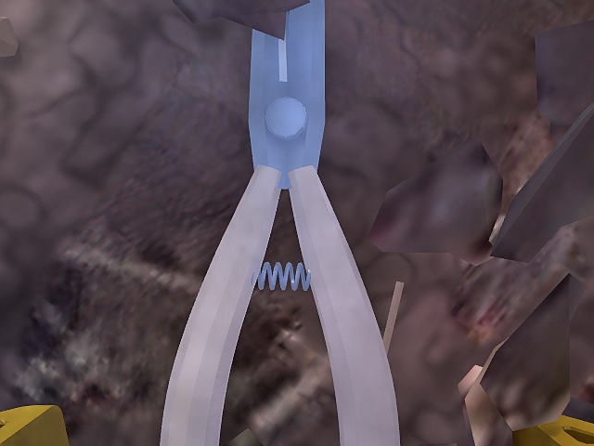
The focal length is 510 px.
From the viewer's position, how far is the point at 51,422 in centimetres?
8.7

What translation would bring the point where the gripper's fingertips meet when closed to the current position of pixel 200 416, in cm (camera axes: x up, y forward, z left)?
(0.0, 0.7, 1.6)

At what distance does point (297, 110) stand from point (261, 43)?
0.055 ft

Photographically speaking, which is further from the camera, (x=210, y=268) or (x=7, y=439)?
(x=210, y=268)

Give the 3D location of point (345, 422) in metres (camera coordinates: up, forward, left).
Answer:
(-0.039, 0.100, -0.010)

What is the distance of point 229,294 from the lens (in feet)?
0.327

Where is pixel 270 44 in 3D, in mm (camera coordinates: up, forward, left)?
(37, 105, 5)

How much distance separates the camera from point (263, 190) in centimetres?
10.2

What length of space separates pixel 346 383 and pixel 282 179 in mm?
42

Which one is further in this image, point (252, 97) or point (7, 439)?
point (252, 97)

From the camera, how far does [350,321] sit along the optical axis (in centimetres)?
9.9

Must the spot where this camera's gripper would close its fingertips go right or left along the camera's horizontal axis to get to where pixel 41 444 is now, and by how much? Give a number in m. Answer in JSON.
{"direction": "left", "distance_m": 0.040}

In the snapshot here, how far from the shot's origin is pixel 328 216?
0.102 m

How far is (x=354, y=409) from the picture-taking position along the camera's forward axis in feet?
0.323

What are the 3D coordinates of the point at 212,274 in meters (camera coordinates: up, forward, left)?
(-0.010, 0.101, 0.017)

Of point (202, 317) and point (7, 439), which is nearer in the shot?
point (7, 439)

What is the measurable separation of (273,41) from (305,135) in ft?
0.069

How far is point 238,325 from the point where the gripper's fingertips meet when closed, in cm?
2.2

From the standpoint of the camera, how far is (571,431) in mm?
81

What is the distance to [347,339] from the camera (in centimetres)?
9.9

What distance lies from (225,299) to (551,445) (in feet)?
0.196

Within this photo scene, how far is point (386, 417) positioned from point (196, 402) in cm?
3.7

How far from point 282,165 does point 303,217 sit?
0.012 meters

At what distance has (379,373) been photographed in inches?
3.91
